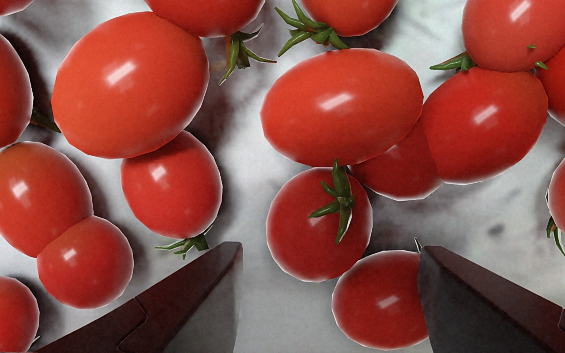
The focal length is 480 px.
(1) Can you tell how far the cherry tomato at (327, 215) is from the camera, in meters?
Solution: I'd estimate 0.111 m.
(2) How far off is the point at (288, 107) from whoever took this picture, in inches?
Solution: About 4.1 in.
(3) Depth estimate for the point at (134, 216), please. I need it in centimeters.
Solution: It's roughly 14.0 cm from the lens.
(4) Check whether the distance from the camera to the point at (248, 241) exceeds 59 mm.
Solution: Yep.
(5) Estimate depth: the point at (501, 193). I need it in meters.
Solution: I'd say 0.134 m.
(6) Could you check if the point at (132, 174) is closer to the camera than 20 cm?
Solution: Yep.
